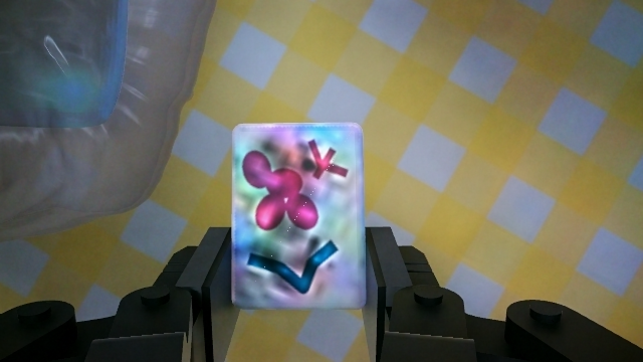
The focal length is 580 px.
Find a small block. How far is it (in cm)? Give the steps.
Position in the image: (273, 199)
Edges: (298, 122), (298, 309)
Span in pixels = 309 - 122 = 187 px
True span: about 4.2 cm
Distance from the camera = focal length * true span / span in pixels = 580 * 4.2 / 187 = 13.0 cm
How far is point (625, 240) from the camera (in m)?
0.309
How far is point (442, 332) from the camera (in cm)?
9.0
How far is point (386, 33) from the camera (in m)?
0.310
